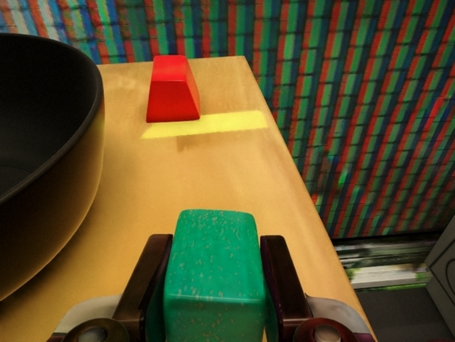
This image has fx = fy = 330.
Measure the sideways offset of the red cube at 179,79 from the jaws.
A: 2.9 centimetres to the right B: 2.9 centimetres to the left
B
wrist view, how much up or down to line the jaws with the red cube at 179,79?
A: 5.0 centimetres up B: 5.0 centimetres down
A
How far away does the red cube at 179,79 sit from the point where this was shot?
A: 22.1 centimetres B: 31.3 centimetres
A
